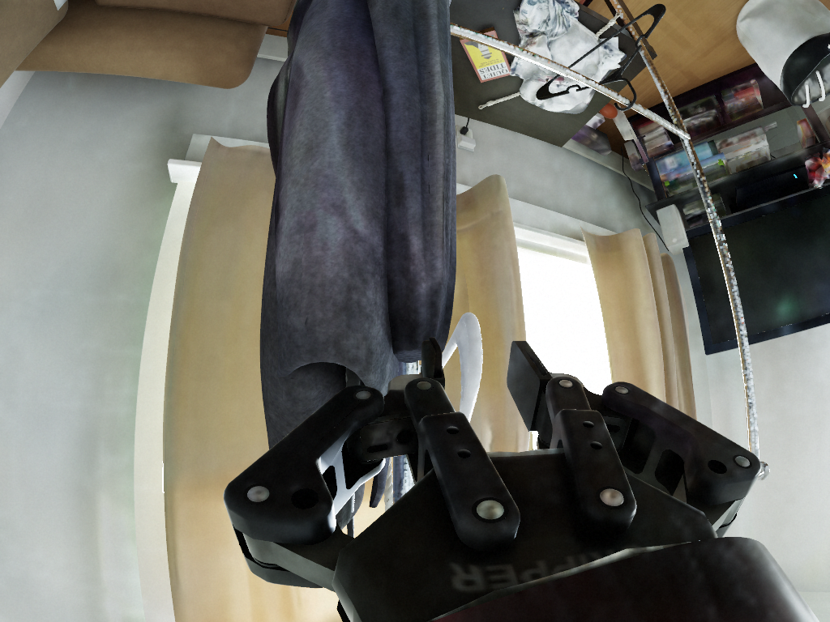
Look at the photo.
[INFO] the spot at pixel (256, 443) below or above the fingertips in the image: Below.
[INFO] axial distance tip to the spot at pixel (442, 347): 1.2 inches.
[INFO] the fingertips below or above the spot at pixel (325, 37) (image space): Below.
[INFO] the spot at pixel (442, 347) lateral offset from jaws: Left 0.4 inches.
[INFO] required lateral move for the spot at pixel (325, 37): Left.
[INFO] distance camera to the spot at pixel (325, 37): 8.0 inches.
